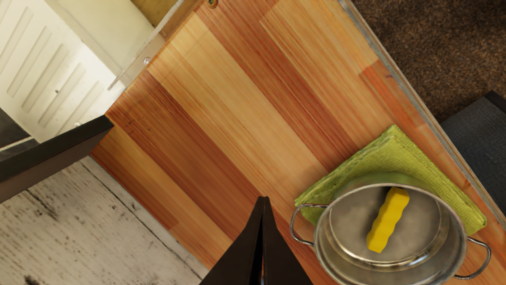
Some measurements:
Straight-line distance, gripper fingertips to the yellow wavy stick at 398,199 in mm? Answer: roughly 96 mm
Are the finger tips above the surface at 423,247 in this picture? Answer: yes
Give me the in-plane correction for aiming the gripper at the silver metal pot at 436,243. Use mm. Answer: 126 mm right, 59 mm down
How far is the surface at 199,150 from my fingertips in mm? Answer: roughly 106 mm
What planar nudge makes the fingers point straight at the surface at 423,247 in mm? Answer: 119 mm right, 66 mm down
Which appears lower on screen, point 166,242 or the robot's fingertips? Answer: point 166,242
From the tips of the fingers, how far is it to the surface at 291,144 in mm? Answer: roughly 75 mm
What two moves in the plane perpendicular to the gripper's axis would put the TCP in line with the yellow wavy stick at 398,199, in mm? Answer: 89 mm right, 18 mm down
